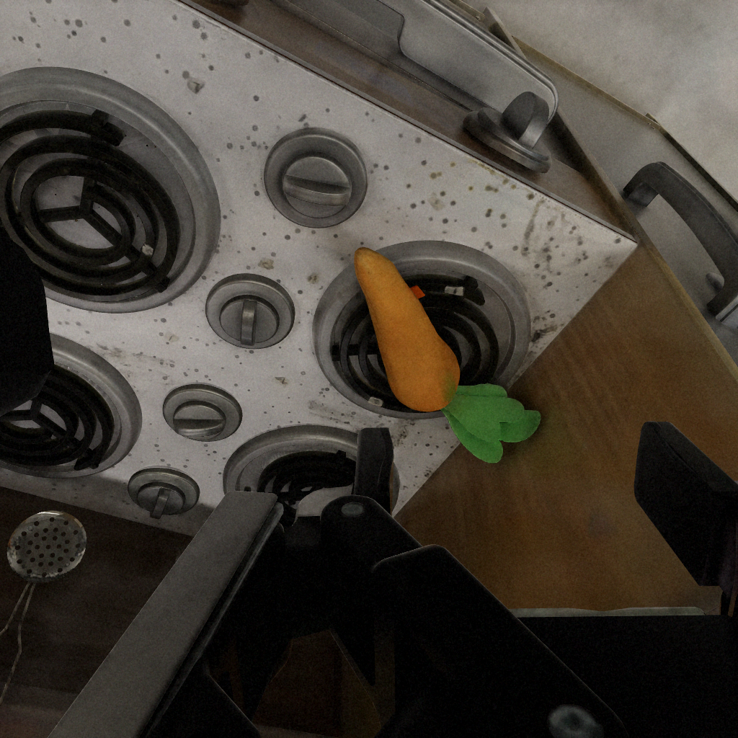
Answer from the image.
[INFO] the hob knob at pixel (303, 183) vs the strainer at pixel (17, 569) closest: the hob knob
[INFO] farthest of the oven knob at pixel (519, 130) and the point at (176, 61): the oven knob at pixel (519, 130)
[INFO] more remote of the carrot plush toy at pixel (428, 379) and the point at (189, 621): the carrot plush toy at pixel (428, 379)
[INFO] nearer the camera, the point at (54, 227) or the point at (81, 676): the point at (54, 227)
[INFO] measured depth of the point at (112, 426): 43.4 centimetres
[INFO] the point at (94, 363) vs the point at (669, 424) nearer: the point at (669, 424)
